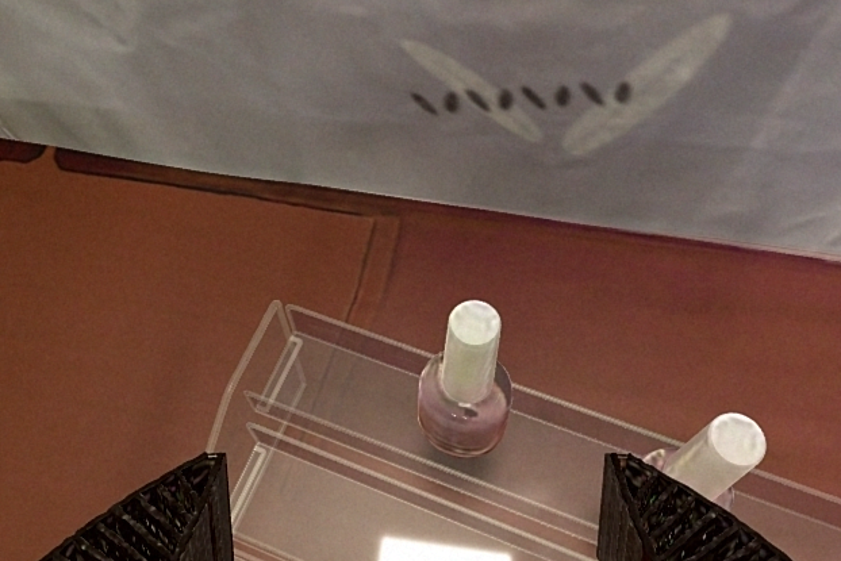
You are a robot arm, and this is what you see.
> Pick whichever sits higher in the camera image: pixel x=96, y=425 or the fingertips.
pixel x=96, y=425
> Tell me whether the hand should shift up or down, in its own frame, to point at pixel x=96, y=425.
down
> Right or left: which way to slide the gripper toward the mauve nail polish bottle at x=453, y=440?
right
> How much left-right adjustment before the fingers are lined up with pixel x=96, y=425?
left by 146mm
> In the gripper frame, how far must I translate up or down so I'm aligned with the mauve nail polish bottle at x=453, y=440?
down by 61mm
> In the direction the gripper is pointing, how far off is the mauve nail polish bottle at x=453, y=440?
99mm
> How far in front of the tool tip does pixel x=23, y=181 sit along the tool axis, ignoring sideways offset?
285mm
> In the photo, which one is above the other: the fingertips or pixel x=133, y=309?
pixel x=133, y=309
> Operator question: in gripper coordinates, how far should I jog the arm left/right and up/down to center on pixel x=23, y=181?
left by 215mm; down by 24mm
